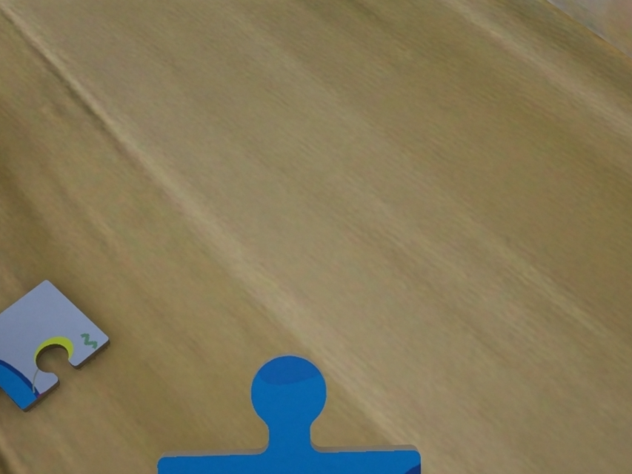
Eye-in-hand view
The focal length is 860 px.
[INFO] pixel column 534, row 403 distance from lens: 0.232m
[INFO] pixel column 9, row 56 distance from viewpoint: 0.316m
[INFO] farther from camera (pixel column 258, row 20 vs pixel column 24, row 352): pixel column 258, row 20
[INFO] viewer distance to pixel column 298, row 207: 0.272m
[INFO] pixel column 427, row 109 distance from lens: 0.296m
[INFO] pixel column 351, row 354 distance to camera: 0.241m
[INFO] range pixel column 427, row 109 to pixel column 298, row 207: 0.061m
